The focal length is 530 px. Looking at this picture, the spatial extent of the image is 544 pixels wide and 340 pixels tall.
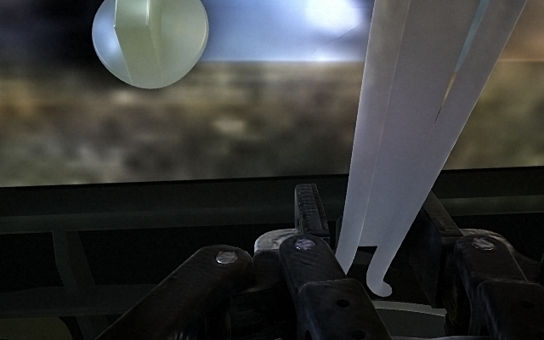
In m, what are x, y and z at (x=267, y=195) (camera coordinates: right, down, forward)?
(-0.002, 0.013, 0.260)

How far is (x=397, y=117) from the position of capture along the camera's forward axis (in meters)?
0.114

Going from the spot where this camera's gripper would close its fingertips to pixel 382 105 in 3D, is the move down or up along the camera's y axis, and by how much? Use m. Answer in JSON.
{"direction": "up", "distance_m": 0.026}

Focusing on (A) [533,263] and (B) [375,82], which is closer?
(B) [375,82]

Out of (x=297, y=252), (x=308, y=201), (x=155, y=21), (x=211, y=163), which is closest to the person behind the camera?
(x=297, y=252)

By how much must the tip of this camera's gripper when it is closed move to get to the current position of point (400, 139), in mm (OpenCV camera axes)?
(1, -20, -52)

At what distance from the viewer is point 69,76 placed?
22.4 cm

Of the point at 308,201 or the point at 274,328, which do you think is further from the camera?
the point at 308,201

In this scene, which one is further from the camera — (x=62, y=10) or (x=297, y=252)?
(x=62, y=10)

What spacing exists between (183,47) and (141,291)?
0.135 m

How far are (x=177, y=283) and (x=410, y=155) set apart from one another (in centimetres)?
6.0

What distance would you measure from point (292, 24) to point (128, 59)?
7.0 centimetres

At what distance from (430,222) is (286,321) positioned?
0.048m

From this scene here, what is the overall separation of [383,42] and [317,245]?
5.1 cm

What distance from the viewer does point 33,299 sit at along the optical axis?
0.282 meters

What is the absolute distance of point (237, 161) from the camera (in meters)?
0.248

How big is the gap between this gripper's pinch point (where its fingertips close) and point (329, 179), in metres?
0.097

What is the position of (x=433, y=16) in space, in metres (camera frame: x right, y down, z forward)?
(0.028, -0.027, 0.093)

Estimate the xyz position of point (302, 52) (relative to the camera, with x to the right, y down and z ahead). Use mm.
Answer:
(13, -50, 226)

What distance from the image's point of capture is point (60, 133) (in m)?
0.236

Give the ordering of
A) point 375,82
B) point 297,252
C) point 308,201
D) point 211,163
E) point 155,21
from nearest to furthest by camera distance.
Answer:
point 375,82, point 297,252, point 308,201, point 155,21, point 211,163

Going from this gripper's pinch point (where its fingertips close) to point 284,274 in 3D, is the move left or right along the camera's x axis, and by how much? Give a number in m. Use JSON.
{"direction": "left", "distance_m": 0.025}

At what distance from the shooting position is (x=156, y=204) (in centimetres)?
25.8

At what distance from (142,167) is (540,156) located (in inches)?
7.32

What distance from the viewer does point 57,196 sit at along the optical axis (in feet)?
0.870

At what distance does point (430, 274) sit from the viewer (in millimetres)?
143

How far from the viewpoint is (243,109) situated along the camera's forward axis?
0.231 meters
